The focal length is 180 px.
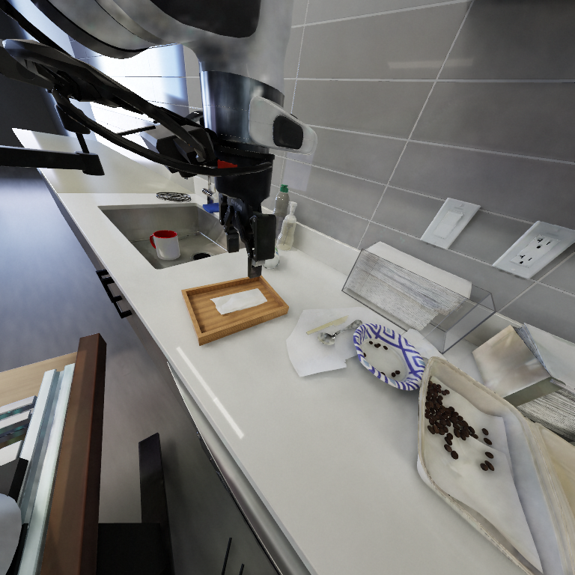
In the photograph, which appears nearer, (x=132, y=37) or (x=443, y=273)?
(x=132, y=37)

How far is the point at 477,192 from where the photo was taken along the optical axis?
416 mm

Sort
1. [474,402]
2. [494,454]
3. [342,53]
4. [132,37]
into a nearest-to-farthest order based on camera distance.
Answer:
[132,37]
[494,454]
[474,402]
[342,53]

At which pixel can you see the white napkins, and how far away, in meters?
(308, 360), 0.362 meters

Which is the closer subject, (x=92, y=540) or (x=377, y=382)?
(x=92, y=540)

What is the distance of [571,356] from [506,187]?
35.9 cm

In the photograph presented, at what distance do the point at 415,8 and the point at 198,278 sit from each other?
2.566 feet

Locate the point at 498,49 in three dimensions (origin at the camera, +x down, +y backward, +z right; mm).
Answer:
(-451, -338, 400)

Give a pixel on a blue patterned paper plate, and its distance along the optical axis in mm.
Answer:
(388,359), 404 mm

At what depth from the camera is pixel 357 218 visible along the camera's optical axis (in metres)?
0.601

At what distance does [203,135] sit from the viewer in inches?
5.45

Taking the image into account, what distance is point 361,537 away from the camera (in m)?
0.201

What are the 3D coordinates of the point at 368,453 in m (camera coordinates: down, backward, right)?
(0.245, -0.263, 0.120)

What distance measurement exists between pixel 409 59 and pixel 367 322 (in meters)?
0.630

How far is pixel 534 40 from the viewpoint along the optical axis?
31.4 cm

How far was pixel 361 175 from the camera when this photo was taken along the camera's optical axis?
1.807ft

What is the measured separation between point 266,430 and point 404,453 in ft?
0.703

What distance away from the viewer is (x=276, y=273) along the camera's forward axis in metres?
0.598

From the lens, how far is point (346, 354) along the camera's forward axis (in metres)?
0.392
